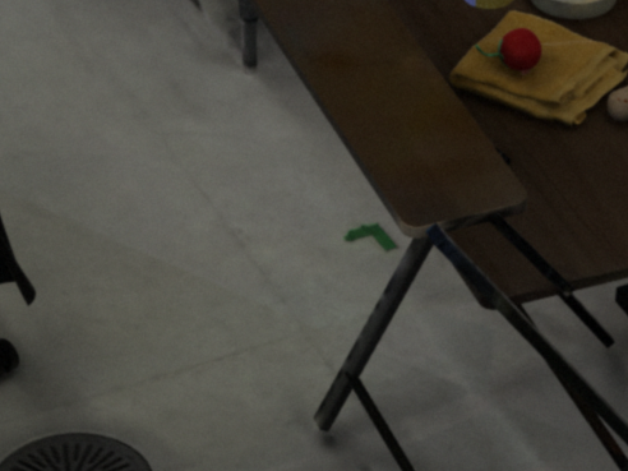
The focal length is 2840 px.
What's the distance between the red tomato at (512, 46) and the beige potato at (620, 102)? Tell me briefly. It comes to 0.15m.
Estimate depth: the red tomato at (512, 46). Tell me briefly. It's roughly 3.49m from the lens.
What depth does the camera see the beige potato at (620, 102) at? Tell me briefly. Roughly 3.45m from the viewpoint.
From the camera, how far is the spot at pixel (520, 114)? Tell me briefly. Looks like 3.48m.
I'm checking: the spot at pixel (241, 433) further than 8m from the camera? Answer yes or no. No
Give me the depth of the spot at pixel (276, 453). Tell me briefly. It's roughly 4.05m from the lens.
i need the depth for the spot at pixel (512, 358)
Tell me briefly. It's about 4.22m away.
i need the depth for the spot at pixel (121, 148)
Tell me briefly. 4.67m, roughly.
